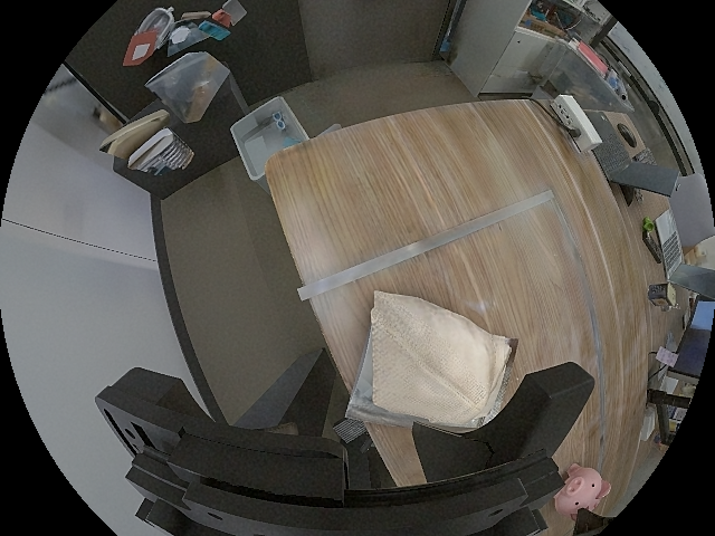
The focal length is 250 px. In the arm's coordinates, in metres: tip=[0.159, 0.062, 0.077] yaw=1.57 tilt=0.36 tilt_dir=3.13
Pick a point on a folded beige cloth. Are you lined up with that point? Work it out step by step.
Folded beige cloth: pixel (439, 379)
Going straight down, the gripper lands at: (353, 363)
Error right in the picture ≈ 0.099 m
Error up in the picture ≈ -0.013 m
Picture right, in the arm's axes = (cos(yaw), sin(yaw)) = (cos(1.57), sin(1.57)) = (0.001, 1.000)
Picture up, in the arm's axes = (-sin(yaw), cos(yaw)) = (-1.000, 0.001)
Move = error right × picture right + error up × picture up = 0.099 × (0.001, 1.000) + (-0.013) × (-1.000, 0.001) = (0.013, 0.099) m
New position = tip + move = (0.159, 0.062) + (0.013, 0.099) = (0.172, 0.161) m
Distance to move = √(0.013² + 0.099²) = 0.100 m
Lined up (within 0.02 m)? 0.100 ≥ 0.02, so no
